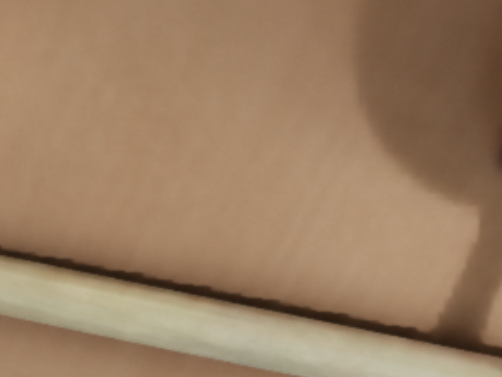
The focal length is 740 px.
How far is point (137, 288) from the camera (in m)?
0.15
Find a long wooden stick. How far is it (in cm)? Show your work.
Pixel: (96, 311)
Endpoints: (276, 371), (288, 313)
Apparent size = √((288 - 276)² + (371 - 313)²) = 59 px
Physical size ≈ 1.2 cm
Depth = focal length × physical size / apparent size = 740 × 1.2 / 59 = 15.1 cm
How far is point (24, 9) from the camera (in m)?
0.14
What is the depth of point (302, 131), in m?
0.15
